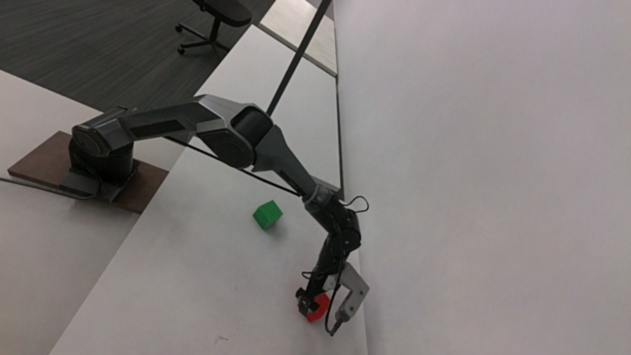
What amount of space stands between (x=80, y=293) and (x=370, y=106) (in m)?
1.138

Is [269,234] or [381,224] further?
[381,224]

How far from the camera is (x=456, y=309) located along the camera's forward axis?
1.536 ft

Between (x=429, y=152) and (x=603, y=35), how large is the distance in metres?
0.374

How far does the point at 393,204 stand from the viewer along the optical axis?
745 millimetres

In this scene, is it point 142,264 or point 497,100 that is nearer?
point 142,264

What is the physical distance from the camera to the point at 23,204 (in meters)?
0.457

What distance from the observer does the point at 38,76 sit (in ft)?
4.336

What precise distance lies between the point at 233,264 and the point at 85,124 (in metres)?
0.383

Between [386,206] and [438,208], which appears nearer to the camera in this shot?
[438,208]

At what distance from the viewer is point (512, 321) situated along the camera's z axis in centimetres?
38.9

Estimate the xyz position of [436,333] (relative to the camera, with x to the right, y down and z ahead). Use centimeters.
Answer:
(24.2, 31.2, 48.4)

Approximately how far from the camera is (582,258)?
0.350 metres

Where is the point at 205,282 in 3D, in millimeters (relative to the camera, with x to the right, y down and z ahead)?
(-231, 221, 507)

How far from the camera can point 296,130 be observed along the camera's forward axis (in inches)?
40.00

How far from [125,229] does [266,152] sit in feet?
1.326

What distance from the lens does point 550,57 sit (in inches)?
19.87

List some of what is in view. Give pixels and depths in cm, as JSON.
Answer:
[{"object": "green cube", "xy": [266, 211], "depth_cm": 63.5}]
